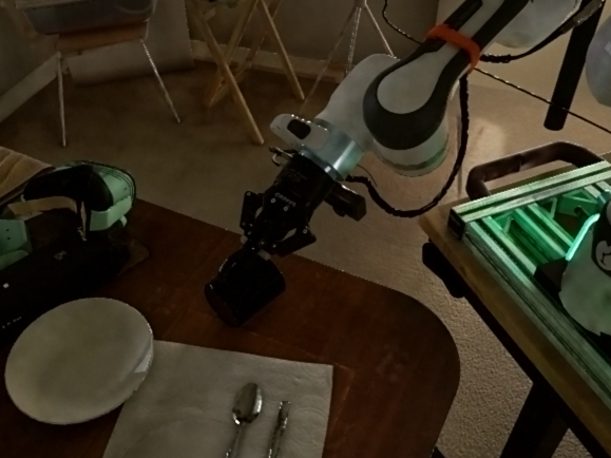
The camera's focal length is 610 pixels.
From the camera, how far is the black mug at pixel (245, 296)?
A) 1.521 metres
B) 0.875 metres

B) 0.875 metres

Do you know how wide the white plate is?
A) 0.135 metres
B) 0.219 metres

B) 0.219 metres

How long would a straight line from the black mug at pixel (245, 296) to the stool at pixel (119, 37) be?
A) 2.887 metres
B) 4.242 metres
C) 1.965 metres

C) 1.965 metres

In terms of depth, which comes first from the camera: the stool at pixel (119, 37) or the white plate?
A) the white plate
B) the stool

A) the white plate

